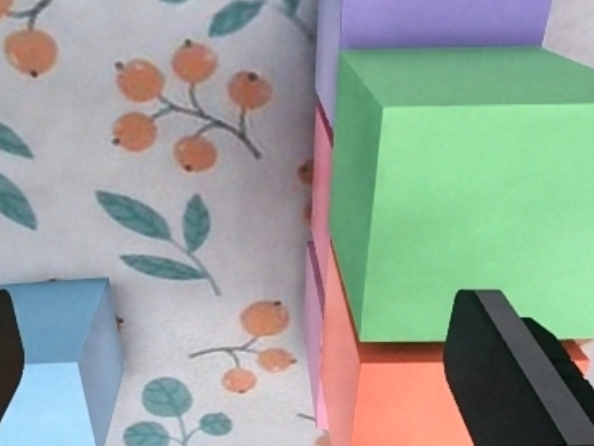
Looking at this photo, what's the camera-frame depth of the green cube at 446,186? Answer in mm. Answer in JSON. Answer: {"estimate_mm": 144}
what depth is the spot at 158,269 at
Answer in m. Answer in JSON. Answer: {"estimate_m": 0.31}
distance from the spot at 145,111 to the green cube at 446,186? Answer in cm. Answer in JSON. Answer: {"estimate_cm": 18}
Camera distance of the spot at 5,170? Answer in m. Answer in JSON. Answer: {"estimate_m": 0.28}
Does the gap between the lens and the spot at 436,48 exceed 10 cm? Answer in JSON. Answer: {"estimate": true}
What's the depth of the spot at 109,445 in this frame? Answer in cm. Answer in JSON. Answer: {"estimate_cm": 38}
